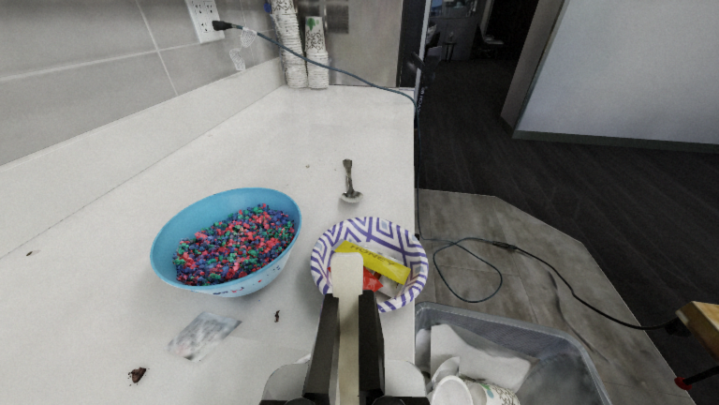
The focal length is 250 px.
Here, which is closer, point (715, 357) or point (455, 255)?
point (715, 357)

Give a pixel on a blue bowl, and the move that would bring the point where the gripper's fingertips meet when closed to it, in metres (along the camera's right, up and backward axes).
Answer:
[203, 218], offset (-0.223, 0.021, -0.256)

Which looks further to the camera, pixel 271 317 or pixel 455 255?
pixel 455 255

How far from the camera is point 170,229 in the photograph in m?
0.323

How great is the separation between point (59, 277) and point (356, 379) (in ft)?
1.493

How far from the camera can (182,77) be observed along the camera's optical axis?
0.634m

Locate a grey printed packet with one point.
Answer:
[205, 331]

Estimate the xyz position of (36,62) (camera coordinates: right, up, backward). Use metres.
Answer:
(-0.498, 0.216, -0.382)

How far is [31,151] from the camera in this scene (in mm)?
387

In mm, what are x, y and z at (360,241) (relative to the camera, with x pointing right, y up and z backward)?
(2, -59, -376)

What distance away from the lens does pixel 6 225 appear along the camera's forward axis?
35.8cm

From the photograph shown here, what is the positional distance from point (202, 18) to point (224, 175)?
1.566ft

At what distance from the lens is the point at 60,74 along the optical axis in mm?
410

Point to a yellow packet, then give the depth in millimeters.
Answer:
(379, 262), 322 millimeters

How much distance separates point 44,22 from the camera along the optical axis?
0.386m

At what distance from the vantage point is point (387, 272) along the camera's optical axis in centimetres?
31.4

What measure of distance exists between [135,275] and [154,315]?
8.3cm

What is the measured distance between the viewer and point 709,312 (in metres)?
0.427

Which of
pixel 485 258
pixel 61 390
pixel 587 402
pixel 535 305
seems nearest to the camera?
pixel 61 390

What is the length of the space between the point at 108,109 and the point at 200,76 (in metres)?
0.274
